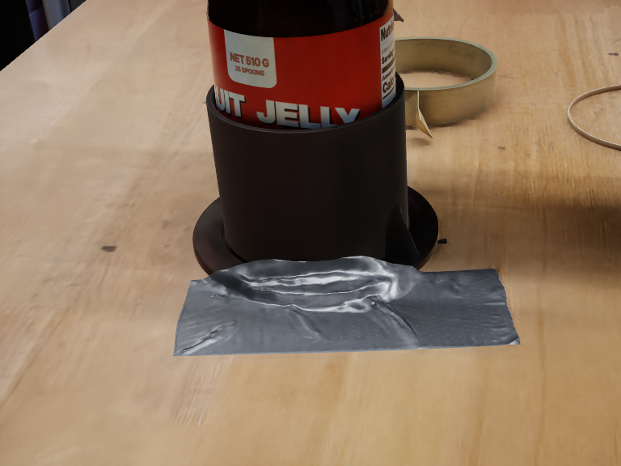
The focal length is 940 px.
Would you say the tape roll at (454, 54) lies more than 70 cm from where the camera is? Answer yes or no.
no
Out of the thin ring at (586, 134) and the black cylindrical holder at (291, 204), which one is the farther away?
the thin ring
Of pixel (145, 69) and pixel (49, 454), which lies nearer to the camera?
pixel (49, 454)
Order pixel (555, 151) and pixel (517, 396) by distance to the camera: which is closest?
pixel (517, 396)
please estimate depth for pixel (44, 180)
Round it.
46 cm
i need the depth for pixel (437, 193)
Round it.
43 cm
